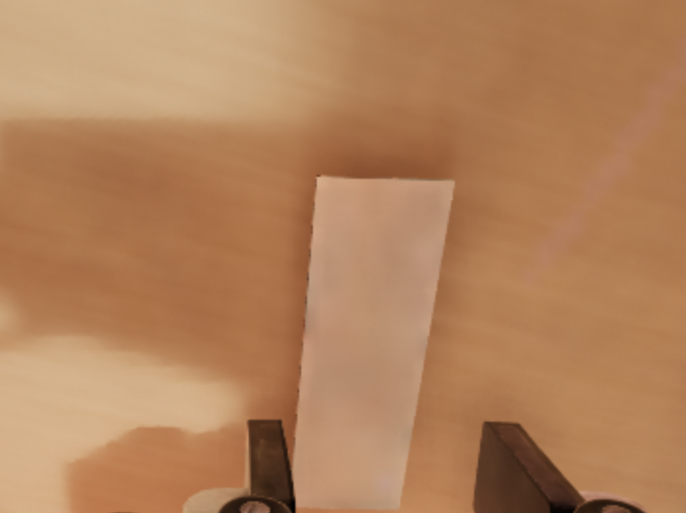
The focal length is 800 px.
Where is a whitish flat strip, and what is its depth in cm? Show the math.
Location: (343, 428)
Endpoints: (303, 337), (427, 347)
Span in pixels = √((427 - 303)² + (347 - 337)²) = 124 px
True span ≈ 2.8 cm
Distance from the camera = focal length · true span / span in pixels = 800 · 2.8 / 124 = 18.1 cm
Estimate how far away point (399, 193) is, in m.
0.16
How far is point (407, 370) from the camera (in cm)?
18.0
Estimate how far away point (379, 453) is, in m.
0.19
